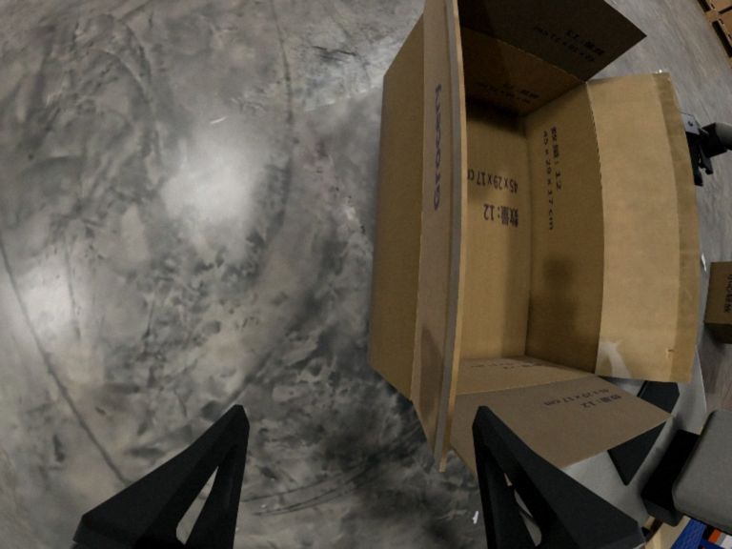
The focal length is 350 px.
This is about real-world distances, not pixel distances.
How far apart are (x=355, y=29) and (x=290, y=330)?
506 mm

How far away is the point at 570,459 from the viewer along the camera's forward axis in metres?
0.215

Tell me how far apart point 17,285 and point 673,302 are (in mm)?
950

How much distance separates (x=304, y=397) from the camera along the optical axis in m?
0.463

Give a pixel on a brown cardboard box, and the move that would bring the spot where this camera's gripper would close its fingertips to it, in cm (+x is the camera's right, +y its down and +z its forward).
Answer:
(552, 226), offset (30.8, -13.4, 38.4)

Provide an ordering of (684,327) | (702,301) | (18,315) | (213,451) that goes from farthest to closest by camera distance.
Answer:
(702,301) → (18,315) → (684,327) → (213,451)

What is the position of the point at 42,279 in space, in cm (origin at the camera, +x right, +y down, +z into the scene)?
(-48.9, 0.8, 36.0)

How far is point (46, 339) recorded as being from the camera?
359 mm

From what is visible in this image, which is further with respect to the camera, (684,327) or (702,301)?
(702,301)

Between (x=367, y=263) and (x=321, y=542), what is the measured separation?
47.9cm

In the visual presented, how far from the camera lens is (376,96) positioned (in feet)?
1.631

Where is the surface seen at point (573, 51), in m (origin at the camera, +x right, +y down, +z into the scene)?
(0.292, -0.313, 0.354)

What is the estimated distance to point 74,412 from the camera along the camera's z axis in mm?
368

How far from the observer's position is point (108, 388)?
1.270ft

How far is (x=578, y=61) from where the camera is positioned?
36.9 centimetres

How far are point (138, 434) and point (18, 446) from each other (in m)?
0.284

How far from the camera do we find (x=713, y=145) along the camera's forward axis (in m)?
0.348
